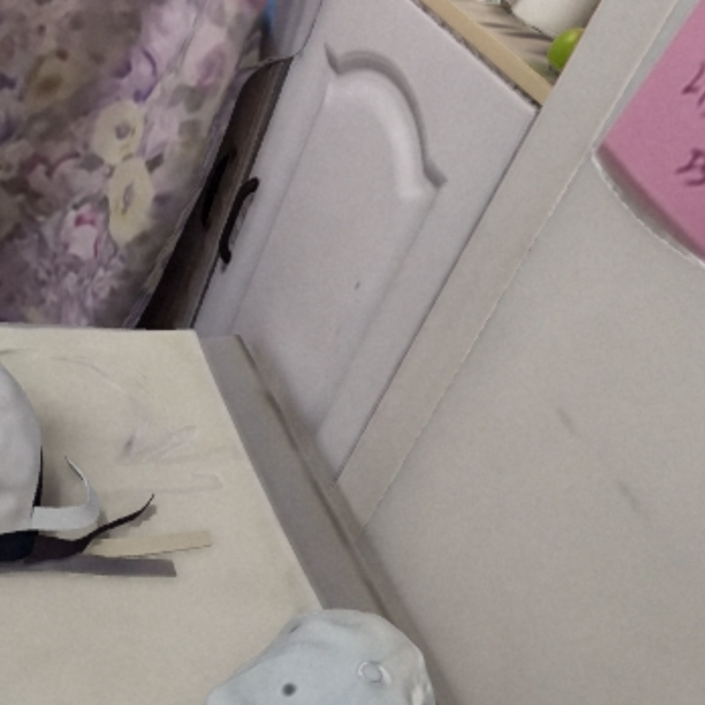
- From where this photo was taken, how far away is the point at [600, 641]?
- 70.6 centimetres
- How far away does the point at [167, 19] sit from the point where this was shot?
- 111.1 centimetres
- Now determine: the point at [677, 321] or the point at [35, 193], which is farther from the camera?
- The point at [35, 193]
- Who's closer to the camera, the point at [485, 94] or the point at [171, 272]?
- The point at [485, 94]
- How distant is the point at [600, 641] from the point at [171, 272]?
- 88.7 centimetres
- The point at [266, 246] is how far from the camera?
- 117.6 centimetres
